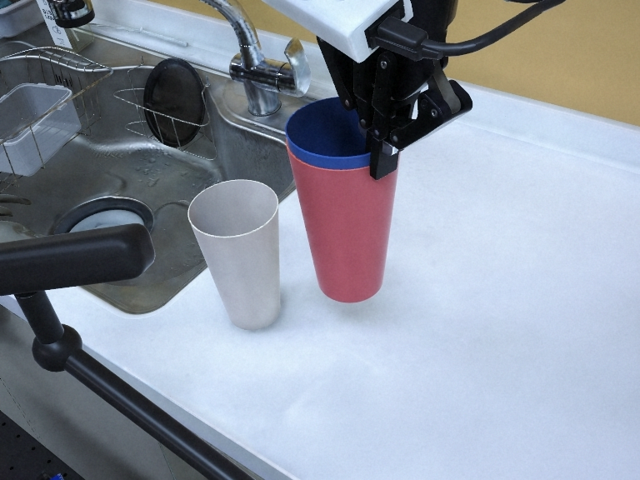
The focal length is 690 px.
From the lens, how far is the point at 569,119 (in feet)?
3.100

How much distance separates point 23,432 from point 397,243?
1.663 ft

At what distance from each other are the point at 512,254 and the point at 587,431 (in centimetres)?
24.5

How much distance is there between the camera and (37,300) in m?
0.445

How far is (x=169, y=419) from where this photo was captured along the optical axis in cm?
46.7

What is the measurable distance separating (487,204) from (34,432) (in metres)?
0.992

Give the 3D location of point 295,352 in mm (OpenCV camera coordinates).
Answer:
(-26, 121, 742)

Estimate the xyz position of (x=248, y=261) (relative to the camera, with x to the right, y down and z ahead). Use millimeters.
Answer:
(-71, 21, 683)

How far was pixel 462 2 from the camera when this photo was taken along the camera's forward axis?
0.947 m

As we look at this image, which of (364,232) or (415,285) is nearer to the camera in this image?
(364,232)

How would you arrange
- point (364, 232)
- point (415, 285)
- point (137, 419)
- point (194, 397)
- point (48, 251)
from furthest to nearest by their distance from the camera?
1. point (415, 285)
2. point (194, 397)
3. point (364, 232)
4. point (137, 419)
5. point (48, 251)

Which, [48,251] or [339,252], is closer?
[48,251]

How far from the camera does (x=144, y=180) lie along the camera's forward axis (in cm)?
134.5

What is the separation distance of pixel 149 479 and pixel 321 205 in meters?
0.669

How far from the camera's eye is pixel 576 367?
0.699 metres

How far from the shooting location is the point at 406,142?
0.451 meters

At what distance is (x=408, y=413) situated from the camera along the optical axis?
0.674 meters
